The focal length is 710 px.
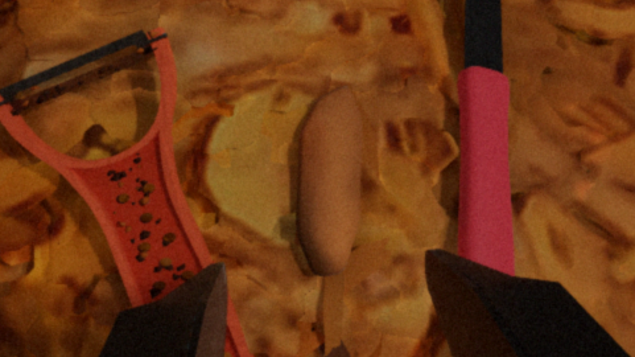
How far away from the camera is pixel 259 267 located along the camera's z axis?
20.5cm

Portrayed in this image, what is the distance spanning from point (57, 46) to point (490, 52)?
14.1 cm

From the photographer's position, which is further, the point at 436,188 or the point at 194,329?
the point at 436,188

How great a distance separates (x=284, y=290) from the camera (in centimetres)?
20.7

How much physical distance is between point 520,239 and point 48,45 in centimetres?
15.9

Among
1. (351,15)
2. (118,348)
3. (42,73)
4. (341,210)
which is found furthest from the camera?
(351,15)

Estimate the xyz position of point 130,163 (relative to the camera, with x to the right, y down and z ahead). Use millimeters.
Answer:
(-53, -4, 198)

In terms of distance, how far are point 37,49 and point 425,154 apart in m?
0.121

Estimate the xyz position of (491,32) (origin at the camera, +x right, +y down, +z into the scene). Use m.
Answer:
(0.060, -0.050, 0.249)

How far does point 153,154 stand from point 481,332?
0.403ft

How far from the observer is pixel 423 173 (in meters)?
0.227

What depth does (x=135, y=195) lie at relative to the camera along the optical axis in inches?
7.87

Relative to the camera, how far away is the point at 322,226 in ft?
0.673

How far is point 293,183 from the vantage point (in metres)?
0.211

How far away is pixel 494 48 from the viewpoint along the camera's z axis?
0.248 m

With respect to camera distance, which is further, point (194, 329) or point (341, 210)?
point (341, 210)

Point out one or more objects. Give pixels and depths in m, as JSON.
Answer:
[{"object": "red peeler", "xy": [108, 179], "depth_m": 0.199}, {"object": "carrot offcut", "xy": [333, 134], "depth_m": 0.210}, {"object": "small knife", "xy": [490, 233], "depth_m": 0.221}]

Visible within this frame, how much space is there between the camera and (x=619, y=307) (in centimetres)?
24.7
